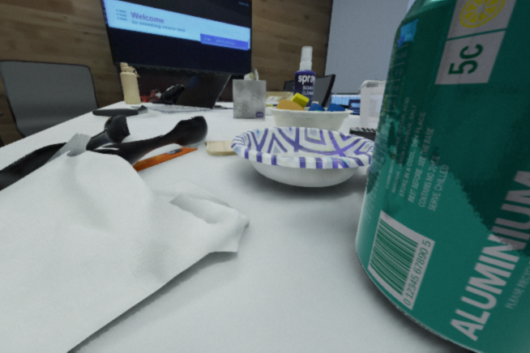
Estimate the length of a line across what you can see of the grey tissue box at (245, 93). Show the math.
Real span ≈ 11.3 cm
Opposite edges: (232, 93), (265, 93)
Apparent span = 265 − 232 = 33 px
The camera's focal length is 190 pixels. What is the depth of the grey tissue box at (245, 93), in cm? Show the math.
Depth = focal length × real span / apparent span = 190 × 11.3 / 33 = 65.1 cm
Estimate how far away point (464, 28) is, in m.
0.046
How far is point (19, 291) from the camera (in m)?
0.075
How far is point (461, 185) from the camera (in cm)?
5.0
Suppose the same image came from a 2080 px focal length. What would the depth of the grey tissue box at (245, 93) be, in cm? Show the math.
Depth = focal length × real span / apparent span = 2080 × 11.3 / 33 = 712.2 cm
